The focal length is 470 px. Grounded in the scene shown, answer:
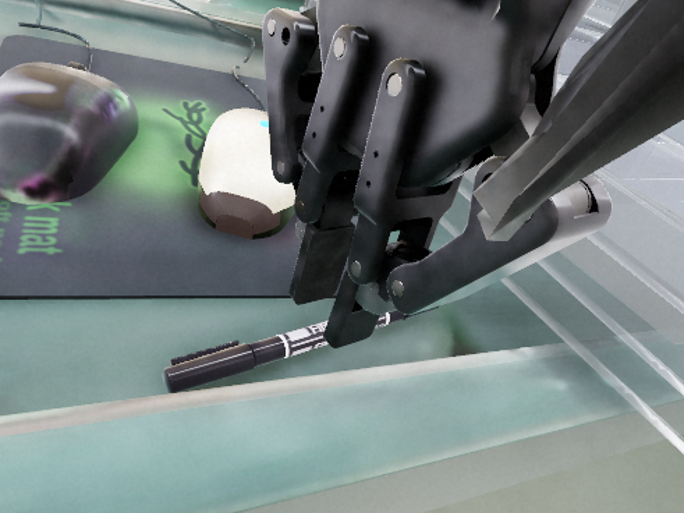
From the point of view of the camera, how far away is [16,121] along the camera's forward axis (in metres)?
0.21

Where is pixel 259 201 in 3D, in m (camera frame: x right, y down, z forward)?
(-0.041, -0.027, 0.240)

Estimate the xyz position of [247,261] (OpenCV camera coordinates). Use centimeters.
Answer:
(-4.6, 0.3, 23.1)

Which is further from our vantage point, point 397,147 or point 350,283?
point 350,283

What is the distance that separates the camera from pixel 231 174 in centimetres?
24.0

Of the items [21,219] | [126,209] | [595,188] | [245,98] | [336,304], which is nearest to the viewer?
[595,188]

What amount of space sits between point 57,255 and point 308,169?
11.5 cm

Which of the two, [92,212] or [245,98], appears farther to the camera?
[245,98]

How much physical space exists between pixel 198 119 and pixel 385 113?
0.23 meters

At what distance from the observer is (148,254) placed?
0.21 m

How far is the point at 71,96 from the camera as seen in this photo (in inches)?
9.22

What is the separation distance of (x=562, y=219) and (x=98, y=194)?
0.21 metres

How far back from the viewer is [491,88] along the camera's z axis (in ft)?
0.37

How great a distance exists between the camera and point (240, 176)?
24.1cm

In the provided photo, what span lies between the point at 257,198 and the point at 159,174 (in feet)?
0.21

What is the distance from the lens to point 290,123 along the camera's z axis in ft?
0.60

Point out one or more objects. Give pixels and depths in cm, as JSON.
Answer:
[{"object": "black computer mouse", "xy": [45, 158], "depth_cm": 21.5}, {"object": "black pen cap", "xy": [195, 377], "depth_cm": 16.5}, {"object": "black marker pen", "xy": [311, 342], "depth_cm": 19.5}]

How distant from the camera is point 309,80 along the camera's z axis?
19.5 centimetres
